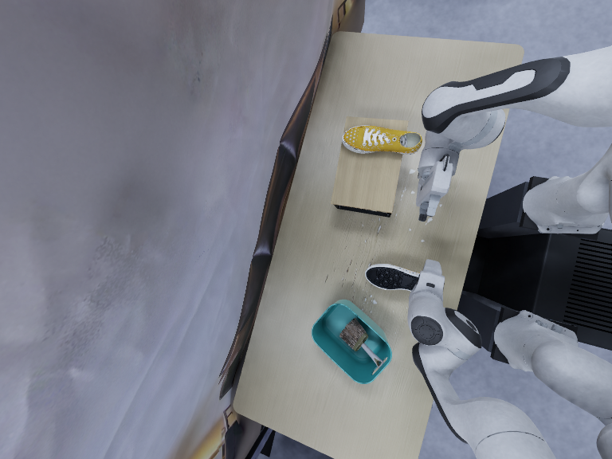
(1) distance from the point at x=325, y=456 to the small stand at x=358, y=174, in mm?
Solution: A straight line from the point at x=325, y=456 to the small stand at x=358, y=174 would be 1804mm long.
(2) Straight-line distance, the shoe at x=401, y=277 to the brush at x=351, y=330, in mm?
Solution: The distance of the shoe at x=401, y=277 from the brush at x=351, y=330 is about 269mm.
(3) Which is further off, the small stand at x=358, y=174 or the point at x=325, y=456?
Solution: Seen from the camera, of the small stand at x=358, y=174 and the point at x=325, y=456 the further one is the point at x=325, y=456.
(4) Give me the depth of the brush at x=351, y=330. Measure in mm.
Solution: The distance between the camera and the brush at x=351, y=330 comes out to 983mm.
